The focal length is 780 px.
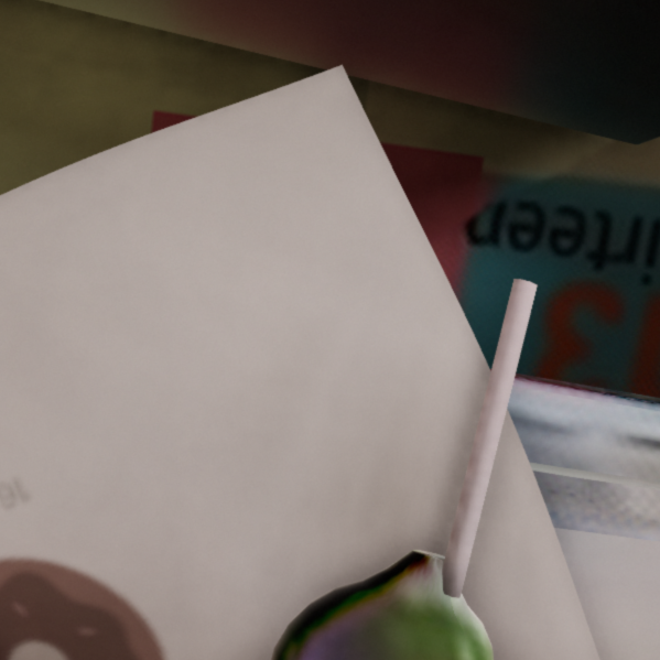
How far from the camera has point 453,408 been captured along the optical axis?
128mm

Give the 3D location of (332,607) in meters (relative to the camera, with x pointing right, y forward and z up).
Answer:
(0.000, 0.101, -0.036)

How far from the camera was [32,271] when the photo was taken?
127 mm

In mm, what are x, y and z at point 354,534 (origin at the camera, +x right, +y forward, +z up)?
(4, 130, -35)

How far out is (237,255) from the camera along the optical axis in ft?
0.41

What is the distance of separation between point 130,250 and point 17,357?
0.03 meters

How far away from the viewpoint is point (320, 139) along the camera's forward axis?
0.12 m

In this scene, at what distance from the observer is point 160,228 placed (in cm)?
12.6

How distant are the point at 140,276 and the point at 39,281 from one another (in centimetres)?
1.7

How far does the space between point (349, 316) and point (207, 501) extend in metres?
0.04

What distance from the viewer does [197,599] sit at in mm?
132

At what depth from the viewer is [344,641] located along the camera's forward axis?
0.10 meters

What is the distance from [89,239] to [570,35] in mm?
129

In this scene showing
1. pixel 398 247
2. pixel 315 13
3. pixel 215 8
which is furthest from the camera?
pixel 215 8

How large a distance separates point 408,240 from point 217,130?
1.37 inches

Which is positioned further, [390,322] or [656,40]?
[656,40]

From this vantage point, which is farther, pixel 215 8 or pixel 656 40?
pixel 215 8

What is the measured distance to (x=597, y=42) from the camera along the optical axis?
0.19 m

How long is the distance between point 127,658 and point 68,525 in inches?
1.02

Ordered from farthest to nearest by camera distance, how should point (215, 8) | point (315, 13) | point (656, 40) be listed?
1. point (215, 8)
2. point (315, 13)
3. point (656, 40)

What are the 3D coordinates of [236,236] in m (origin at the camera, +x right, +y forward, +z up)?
(-0.015, 0.126, 0.015)

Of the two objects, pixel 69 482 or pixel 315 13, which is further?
pixel 315 13

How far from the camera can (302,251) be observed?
0.412ft
